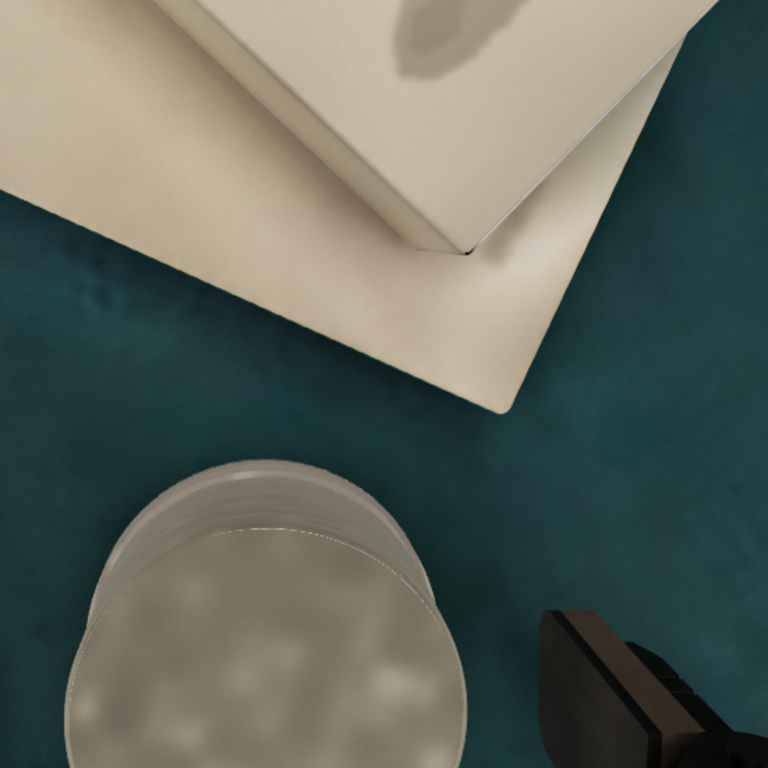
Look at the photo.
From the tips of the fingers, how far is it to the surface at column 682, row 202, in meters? About 0.105 m.
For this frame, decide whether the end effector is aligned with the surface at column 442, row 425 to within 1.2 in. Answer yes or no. no
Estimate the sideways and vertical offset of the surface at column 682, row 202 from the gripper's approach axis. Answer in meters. The gripper should go 0.074 m right and 0.072 m up.
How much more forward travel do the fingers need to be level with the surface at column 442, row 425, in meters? Something like 0.019 m.
